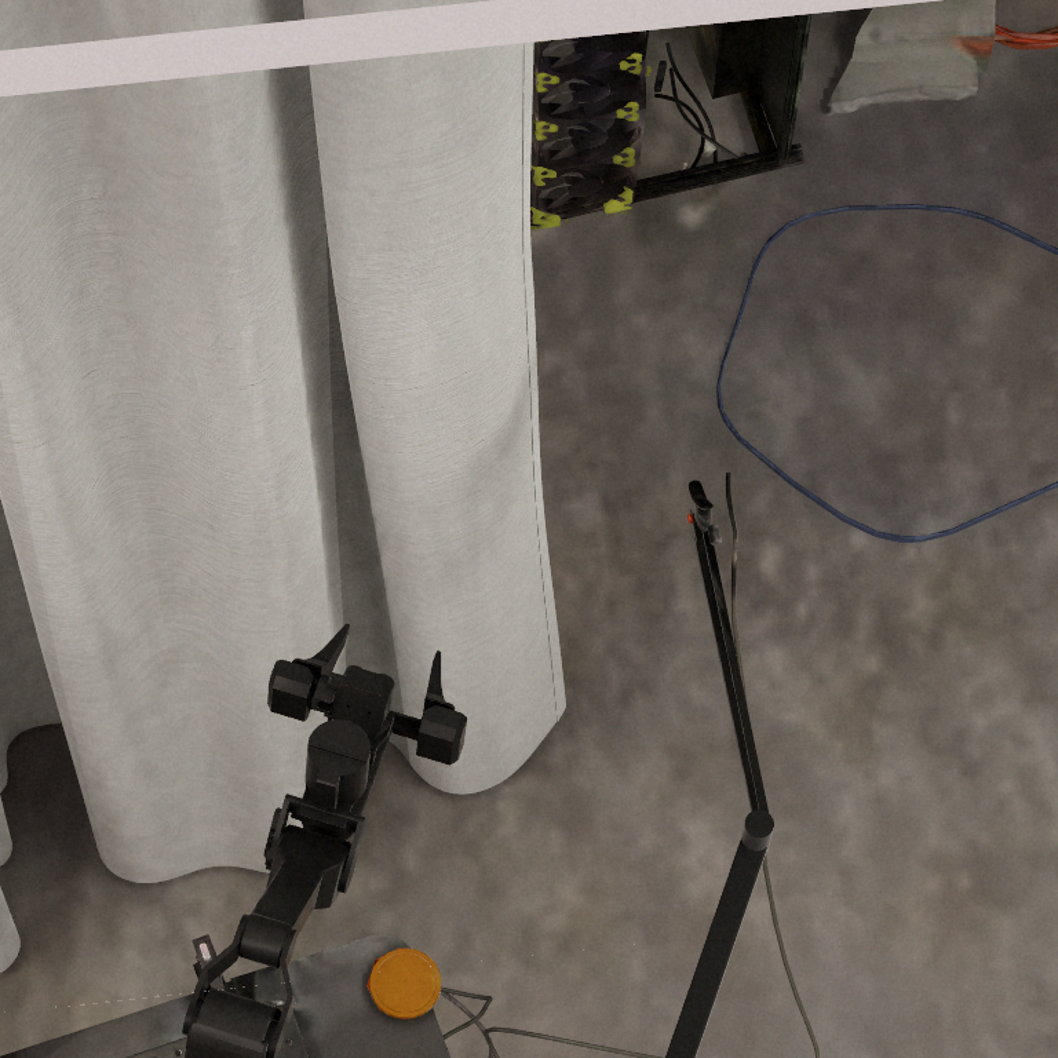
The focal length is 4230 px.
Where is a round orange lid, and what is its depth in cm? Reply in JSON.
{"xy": [405, 981], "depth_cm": 401.5}
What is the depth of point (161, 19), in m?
3.070
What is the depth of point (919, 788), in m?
4.973
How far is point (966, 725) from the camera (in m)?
5.000
